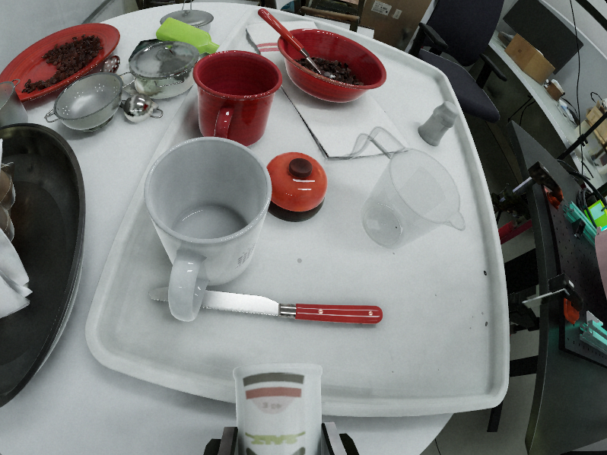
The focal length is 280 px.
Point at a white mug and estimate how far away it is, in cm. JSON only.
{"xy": [198, 223], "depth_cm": 25.8}
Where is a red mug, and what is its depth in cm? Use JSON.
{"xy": [243, 112], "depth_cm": 25.6}
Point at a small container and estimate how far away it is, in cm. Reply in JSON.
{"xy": [283, 449], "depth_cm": 9.3}
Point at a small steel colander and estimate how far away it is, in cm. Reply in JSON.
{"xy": [87, 111], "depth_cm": 30.1}
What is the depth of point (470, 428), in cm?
85.0
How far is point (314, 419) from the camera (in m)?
0.105
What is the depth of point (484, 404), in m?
0.204
